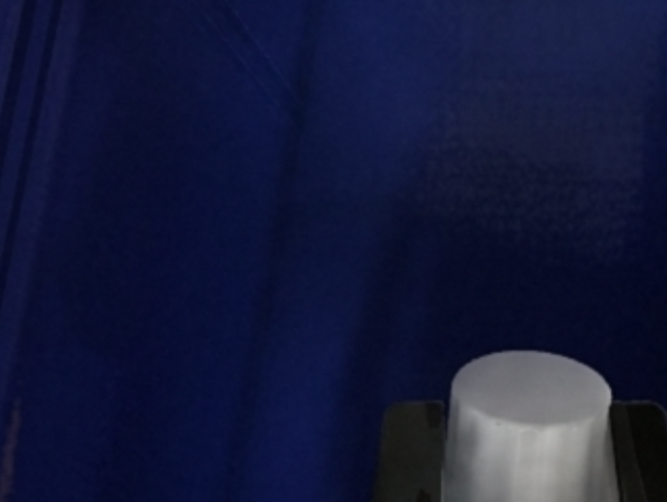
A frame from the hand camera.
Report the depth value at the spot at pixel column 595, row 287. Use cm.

23.8 centimeters

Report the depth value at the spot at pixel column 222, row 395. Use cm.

22.0 centimeters

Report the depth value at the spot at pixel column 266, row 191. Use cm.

23.1 centimeters

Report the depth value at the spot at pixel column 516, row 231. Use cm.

24.1 centimeters

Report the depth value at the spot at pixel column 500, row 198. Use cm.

24.2 centimeters

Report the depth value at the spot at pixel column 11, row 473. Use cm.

12.8 centimeters

